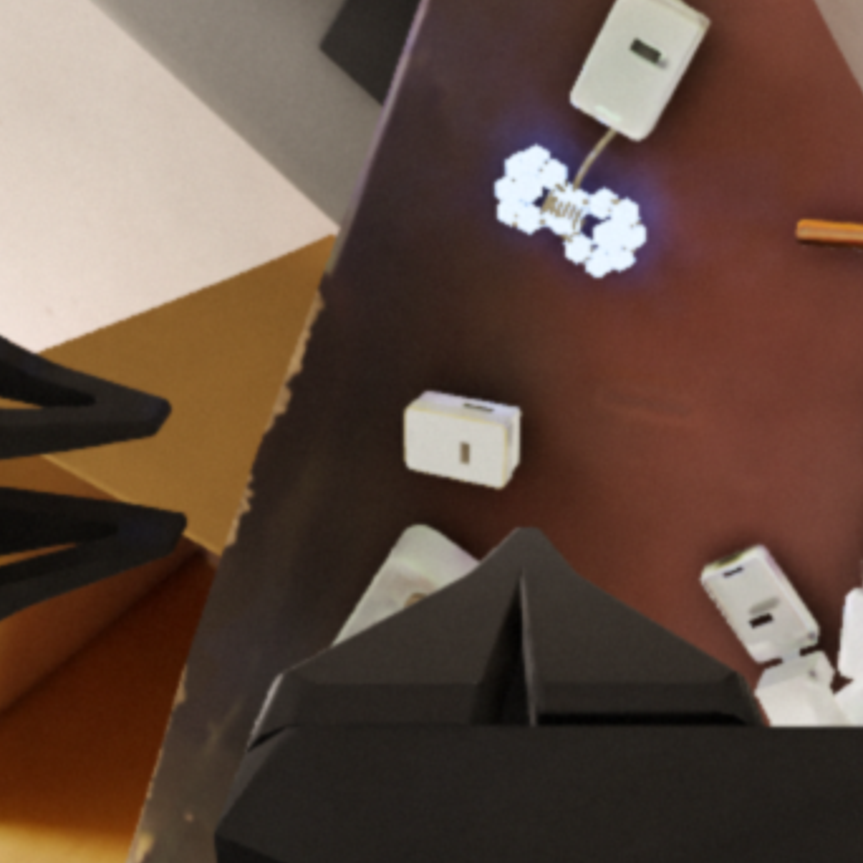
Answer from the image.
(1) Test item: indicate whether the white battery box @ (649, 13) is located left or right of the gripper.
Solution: right
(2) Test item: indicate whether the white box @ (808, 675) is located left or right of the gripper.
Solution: right
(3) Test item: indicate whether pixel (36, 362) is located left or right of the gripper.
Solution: left
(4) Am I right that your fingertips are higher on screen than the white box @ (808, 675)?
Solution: Yes
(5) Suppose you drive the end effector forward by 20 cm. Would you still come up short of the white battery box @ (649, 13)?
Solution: No
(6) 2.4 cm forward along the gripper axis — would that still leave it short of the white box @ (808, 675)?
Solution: Yes
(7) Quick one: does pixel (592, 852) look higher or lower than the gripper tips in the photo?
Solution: Lower
